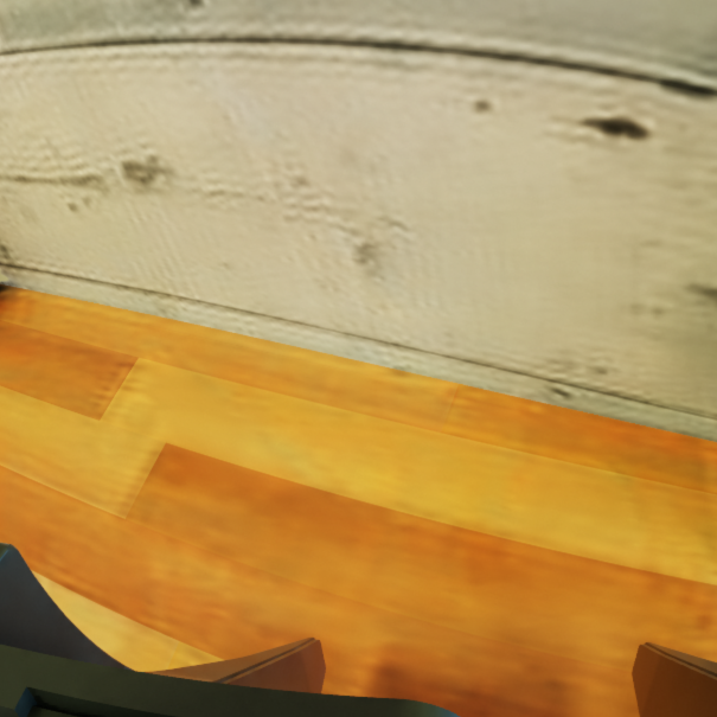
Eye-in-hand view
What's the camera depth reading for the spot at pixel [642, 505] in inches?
7.5 in
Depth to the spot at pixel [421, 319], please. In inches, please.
8.2 in
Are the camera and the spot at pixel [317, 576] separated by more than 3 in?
yes
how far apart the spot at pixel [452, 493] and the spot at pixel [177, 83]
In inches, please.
5.5 in
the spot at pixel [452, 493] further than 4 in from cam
yes
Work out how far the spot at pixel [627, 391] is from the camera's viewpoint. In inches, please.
7.7 in
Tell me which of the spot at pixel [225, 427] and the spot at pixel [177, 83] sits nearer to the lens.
the spot at pixel [177, 83]
